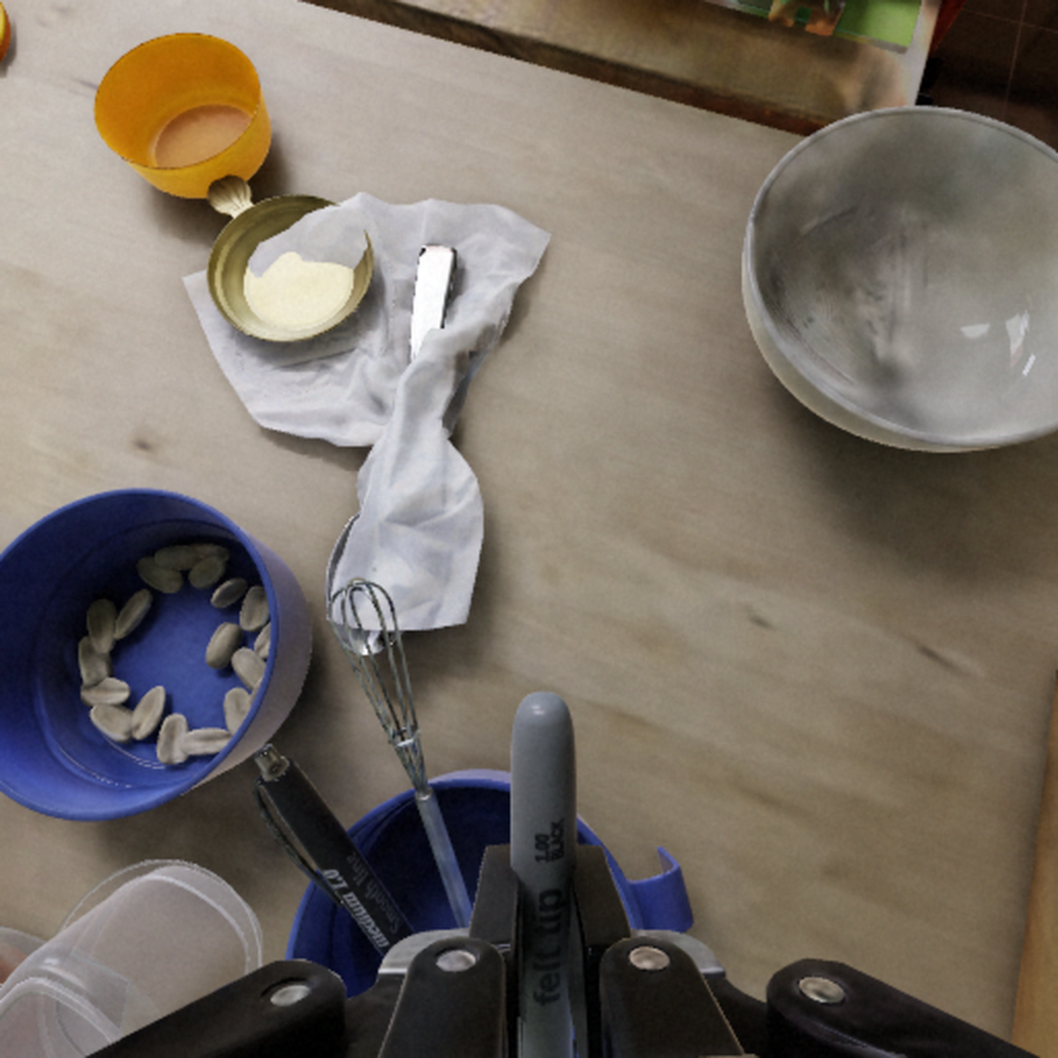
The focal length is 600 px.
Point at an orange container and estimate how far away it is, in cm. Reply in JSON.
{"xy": [172, 89], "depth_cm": 29.8}
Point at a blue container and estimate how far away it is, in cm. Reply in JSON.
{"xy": [42, 736], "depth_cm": 21.3}
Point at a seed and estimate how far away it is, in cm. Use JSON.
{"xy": [230, 637], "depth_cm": 23.5}
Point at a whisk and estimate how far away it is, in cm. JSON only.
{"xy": [439, 846], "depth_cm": 18.5}
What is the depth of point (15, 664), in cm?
21.5
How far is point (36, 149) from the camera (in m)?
0.30
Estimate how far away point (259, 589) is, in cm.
24.0
